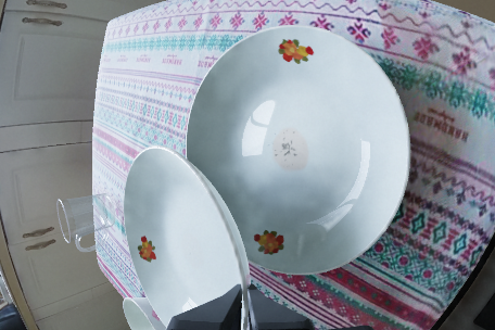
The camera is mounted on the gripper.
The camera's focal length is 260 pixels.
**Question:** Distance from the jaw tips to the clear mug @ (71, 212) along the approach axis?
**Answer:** ~20.2 centimetres

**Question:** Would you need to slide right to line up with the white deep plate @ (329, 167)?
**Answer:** yes

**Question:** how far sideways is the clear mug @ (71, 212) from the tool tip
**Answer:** 29.1 centimetres to the left

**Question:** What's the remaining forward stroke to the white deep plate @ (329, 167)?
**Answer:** ~4.3 centimetres

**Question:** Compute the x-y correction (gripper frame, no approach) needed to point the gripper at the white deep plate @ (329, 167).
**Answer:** 5.9 centimetres to the right, 7.2 centimetres up

